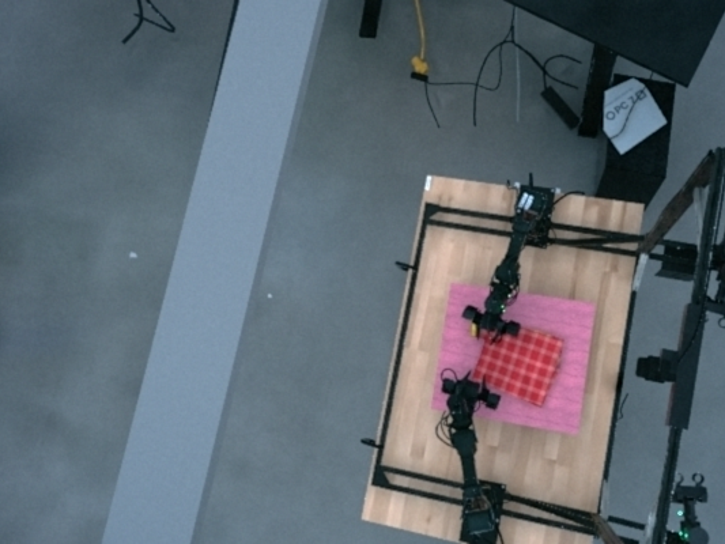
camera to the computer at (622, 158) distance pls
Answer:
Around 2.95 m.
Does pixel (154, 309) sit beyond the 9 m mark from the camera? True or false?
Answer:
False.
Roughly how far is pixel (333, 116) from the computer at (622, 158) in the actual scene?
Answer:
Around 1.49 m.
Which sits closer to the camera, pixel (333, 116) or pixel (654, 420), in this frame?
Answer:
Pixel (654, 420).
which one is more distant pixel (592, 238) or pixel (388, 312)
Answer:
Pixel (388, 312).
At what distance from the camera does pixel (346, 412) appear?
Answer:
Around 3.56 m.
Would you say pixel (698, 142) lies more than 2 m from where the camera is? True or false?
Answer:
True.
